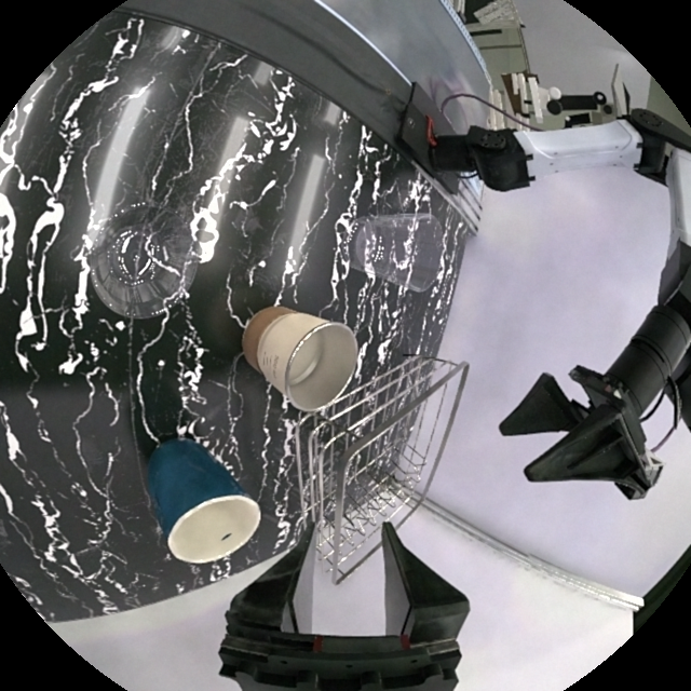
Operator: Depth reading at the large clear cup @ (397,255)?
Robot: 0.251 meters.
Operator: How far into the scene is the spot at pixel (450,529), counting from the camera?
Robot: 0.631 meters.
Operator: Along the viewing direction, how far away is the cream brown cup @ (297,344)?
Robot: 0.198 meters.
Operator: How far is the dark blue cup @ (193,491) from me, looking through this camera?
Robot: 0.163 meters.
